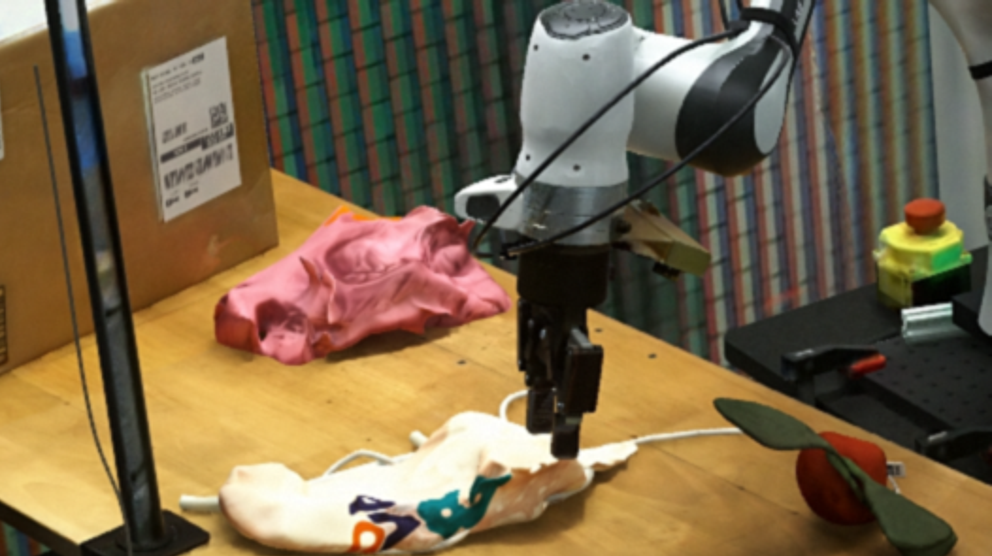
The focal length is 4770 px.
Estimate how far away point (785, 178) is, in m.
5.479
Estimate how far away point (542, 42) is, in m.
3.685
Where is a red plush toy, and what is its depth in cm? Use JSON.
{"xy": [836, 485], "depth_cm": 390.5}
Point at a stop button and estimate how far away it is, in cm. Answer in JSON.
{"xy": [934, 251], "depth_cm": 451.9}
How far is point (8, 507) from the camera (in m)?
4.145
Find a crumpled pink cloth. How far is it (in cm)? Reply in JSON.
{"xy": [423, 259], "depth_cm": 434.6}
